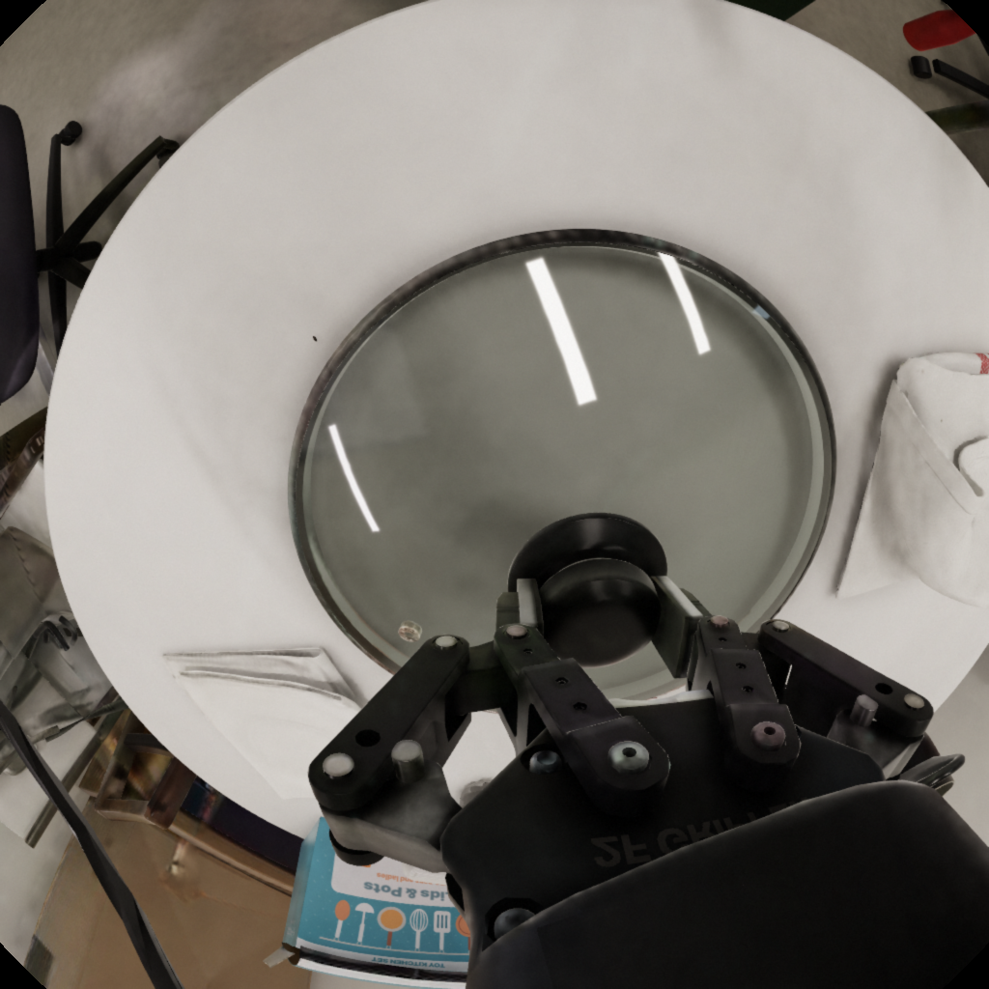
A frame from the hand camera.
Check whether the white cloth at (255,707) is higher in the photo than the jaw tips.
No.
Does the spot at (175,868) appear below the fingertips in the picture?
Yes.
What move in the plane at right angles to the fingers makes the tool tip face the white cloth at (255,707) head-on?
To face the white cloth at (255,707) head-on, the hand should translate 19.5 cm left and 12.0 cm down.
